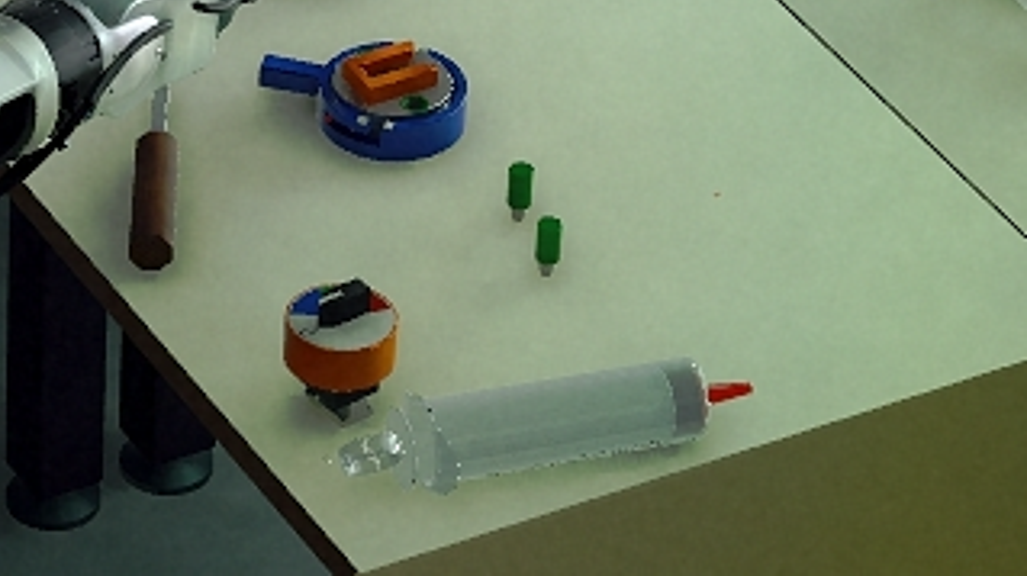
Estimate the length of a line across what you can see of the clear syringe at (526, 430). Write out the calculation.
True size ≈ 16.8 cm
Edges: (338, 455), (710, 406)
Apparent size = sqrt((710 - 338)^2 + (455 - 406)^2) = 375 px
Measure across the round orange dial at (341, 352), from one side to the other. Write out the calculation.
True size ≈ 4.9 cm
Edges: (284, 352), (395, 352)
Apparent size = 395 - 284 = 111 px
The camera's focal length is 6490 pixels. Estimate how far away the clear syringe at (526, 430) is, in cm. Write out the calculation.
Distance from the camera = focal length * true size / apparent size = 6490 * 16.8 / 375 = 290.8 cm
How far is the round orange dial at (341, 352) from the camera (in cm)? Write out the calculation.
Distance from the camera = focal length * true size / apparent size = 6490 * 4.9 / 111 = 286.5 cm
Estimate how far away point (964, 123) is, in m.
3.068
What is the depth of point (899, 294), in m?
2.957
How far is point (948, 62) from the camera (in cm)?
310.9
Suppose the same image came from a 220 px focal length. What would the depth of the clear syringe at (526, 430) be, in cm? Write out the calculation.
Distance from the camera = focal length * true size / apparent size = 220 * 16.8 / 375 = 9.9 cm
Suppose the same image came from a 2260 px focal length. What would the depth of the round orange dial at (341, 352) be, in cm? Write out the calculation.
Distance from the camera = focal length * true size / apparent size = 2260 * 4.9 / 111 = 99.8 cm
